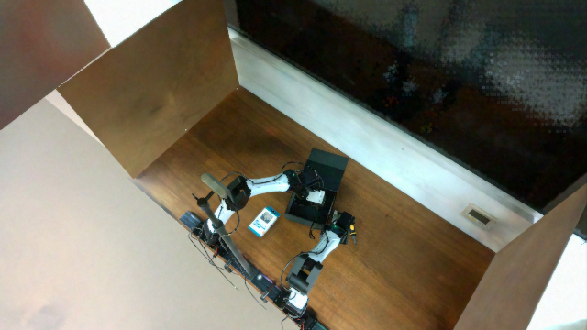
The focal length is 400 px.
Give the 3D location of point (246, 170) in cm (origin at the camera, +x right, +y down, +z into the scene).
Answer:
(-24.4, 3.1, 204.3)

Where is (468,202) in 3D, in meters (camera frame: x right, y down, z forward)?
(0.732, 0.156, 1.659)

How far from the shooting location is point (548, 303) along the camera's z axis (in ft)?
5.986

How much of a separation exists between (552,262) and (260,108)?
1.580m

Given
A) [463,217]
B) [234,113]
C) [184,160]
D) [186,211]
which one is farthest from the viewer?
[234,113]

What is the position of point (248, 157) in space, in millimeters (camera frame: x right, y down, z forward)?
(-239, -41, 2082)

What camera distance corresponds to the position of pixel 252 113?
87.21 inches

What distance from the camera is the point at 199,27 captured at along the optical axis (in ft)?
5.809

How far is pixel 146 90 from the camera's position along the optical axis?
1.743 metres

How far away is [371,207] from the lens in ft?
6.315

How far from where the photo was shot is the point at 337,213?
1.704 meters

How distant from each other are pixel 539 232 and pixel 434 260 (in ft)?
1.769

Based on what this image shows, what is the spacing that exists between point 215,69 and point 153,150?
527mm

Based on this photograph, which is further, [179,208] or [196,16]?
[179,208]

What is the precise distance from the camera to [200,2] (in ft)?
5.519

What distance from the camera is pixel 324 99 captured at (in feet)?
5.978

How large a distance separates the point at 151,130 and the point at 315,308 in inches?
44.71

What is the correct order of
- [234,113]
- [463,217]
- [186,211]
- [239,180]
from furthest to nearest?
[234,113]
[186,211]
[463,217]
[239,180]

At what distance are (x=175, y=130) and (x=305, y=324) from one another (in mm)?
1168

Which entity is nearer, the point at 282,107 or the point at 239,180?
the point at 239,180

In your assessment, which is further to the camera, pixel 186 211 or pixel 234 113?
pixel 234 113

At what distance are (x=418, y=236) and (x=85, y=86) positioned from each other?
60.75 inches

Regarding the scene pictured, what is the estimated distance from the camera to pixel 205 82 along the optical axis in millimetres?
2053
